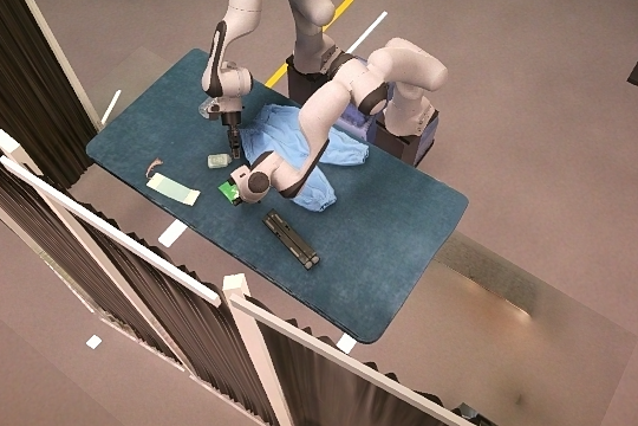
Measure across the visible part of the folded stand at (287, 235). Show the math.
Real span ~ 27.2 cm
Opposite edges: (267, 213), (315, 265)
Span in pixels = sqrt((315 - 267)**2 + (265 - 213)**2) = 71 px
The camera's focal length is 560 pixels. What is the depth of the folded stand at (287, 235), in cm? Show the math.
Distance from the camera = focal length * real span / span in pixels = 560 * 27.2 / 71 = 214.5 cm
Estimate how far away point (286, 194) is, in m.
1.855
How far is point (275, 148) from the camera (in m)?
2.191
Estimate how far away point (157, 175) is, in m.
2.167
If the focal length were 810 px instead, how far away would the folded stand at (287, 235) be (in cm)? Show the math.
Distance from the camera = focal length * real span / span in pixels = 810 * 27.2 / 71 = 310.3 cm
